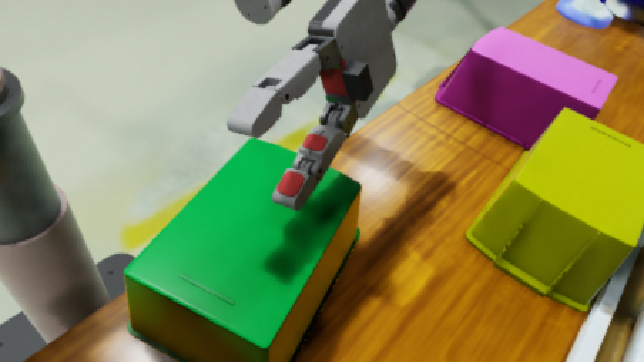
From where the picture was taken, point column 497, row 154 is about 94.9 cm away.
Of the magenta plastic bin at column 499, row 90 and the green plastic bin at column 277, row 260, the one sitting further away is the magenta plastic bin.
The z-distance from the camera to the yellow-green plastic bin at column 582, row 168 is 72.6 cm.
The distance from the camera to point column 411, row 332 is 63.3 cm.
